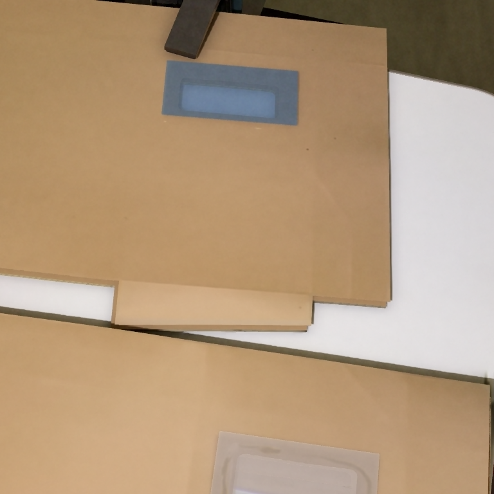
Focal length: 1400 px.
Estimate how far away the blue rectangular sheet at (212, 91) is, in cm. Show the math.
Physical size ≈ 9.5 cm
Endpoints: (164, 87), (297, 98)
Size in the image = sqrt((297 - 164)^2 + (98 - 87)^2) = 133 px
Distance from the camera = focal length * physical size / size in the image = 1400 * 9.5 / 133 = 100.0 cm
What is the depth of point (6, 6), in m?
1.028
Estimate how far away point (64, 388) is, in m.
0.830
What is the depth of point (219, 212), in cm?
92.9
